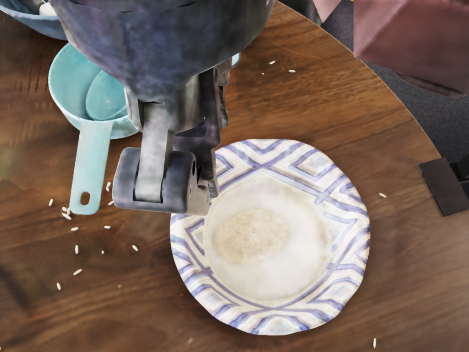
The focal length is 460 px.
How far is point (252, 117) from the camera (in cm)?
41.5
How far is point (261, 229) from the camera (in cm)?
36.5
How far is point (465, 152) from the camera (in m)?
1.64
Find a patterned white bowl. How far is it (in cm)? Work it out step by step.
Location: (316, 195)
Edge pixels: (216, 318), (330, 158)
Apparent size = √((330 − 216)² + (318 − 158)²) = 196 px
True size ≈ 14.8 cm
Depth = focal length × true size / apparent size = 460 × 14.8 / 196 = 34.7 cm
